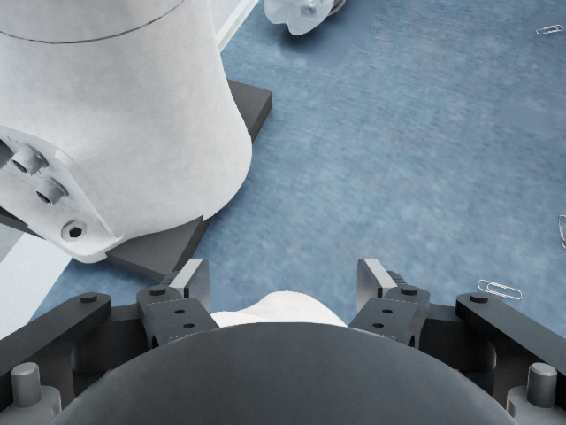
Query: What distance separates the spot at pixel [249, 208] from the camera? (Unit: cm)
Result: Approximately 33.9 cm.
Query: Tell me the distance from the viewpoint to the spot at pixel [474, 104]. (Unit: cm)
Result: About 39.3 cm from the camera.
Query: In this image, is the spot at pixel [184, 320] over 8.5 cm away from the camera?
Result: Yes
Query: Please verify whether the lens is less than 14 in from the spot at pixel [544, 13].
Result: No
